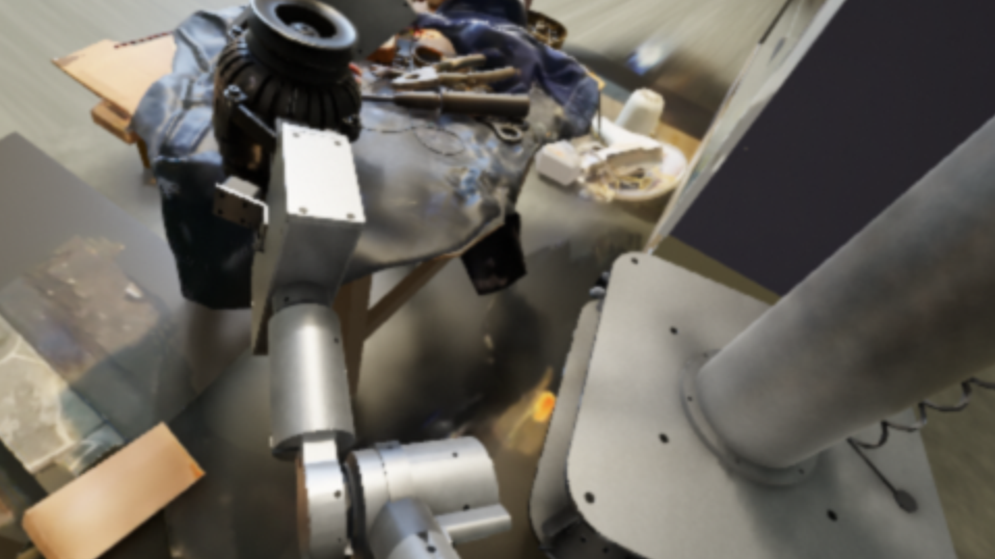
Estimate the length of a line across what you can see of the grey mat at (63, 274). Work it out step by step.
True size ≈ 30.4 cm
Edges: (11, 330), (124, 210)
Size in pixels = √((124 - 11)² + (330 - 210)²) = 165 px
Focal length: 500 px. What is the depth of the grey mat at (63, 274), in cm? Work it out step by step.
Distance from the camera = focal length × true size / size in pixels = 500 × 30.4 / 165 = 92.1 cm
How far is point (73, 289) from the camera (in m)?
0.901
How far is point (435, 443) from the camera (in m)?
0.274
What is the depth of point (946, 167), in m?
0.417
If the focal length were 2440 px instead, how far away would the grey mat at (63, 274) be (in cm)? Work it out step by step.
Distance from the camera = focal length × true size / size in pixels = 2440 × 30.4 / 165 = 449.6 cm
